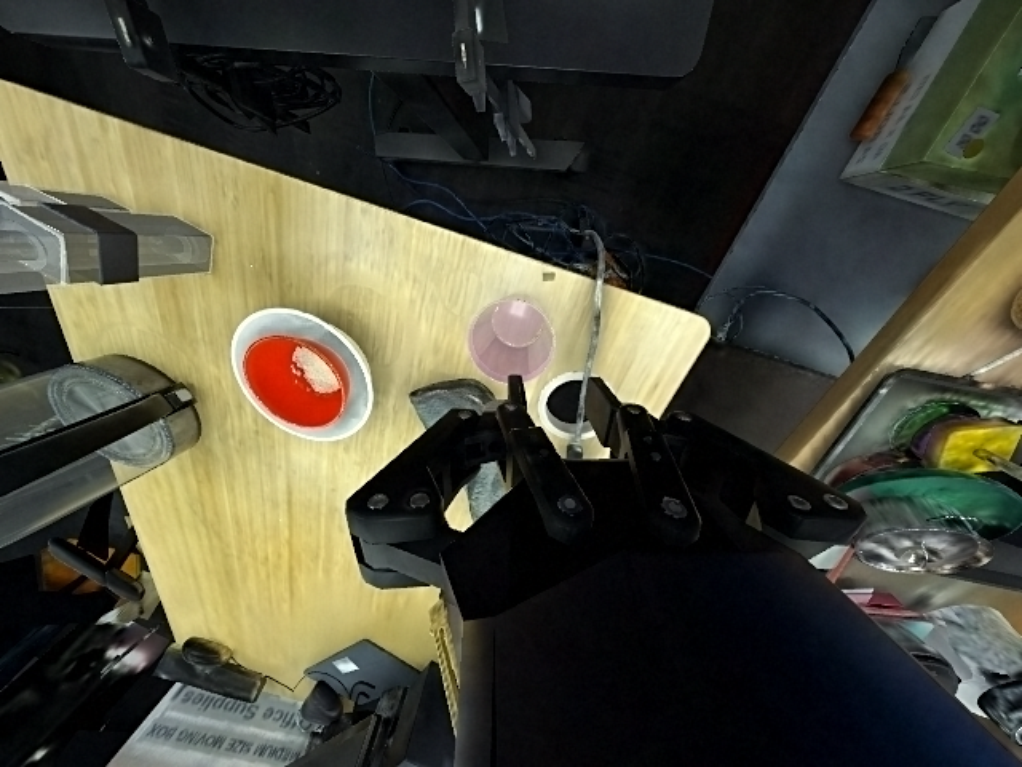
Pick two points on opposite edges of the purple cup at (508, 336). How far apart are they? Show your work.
Real span ≈ 7.6 cm
Endpoints: (491, 302), (530, 380)
Span in the image = sqrt((530 - 491)^2 + (380 - 302)^2) = 87 px
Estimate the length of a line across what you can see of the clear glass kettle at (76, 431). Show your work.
Real span ≈ 15.2 cm
Endpoints: (44, 370), (108, 492)
Span in the image = sqrt((108 - 44)^2 + (492 - 370)^2) = 138 px
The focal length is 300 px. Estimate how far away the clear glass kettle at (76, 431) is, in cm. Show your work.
Distance from the camera = focal length * real span / span in the image = 300 * 15.2 / 138 = 33.0 cm
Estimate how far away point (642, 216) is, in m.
0.950
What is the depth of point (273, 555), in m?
0.557
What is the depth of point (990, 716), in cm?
49.1
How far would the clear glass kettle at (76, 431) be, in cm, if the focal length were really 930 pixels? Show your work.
Distance from the camera = focal length * real span / span in the image = 930 * 15.2 / 138 = 102.4 cm
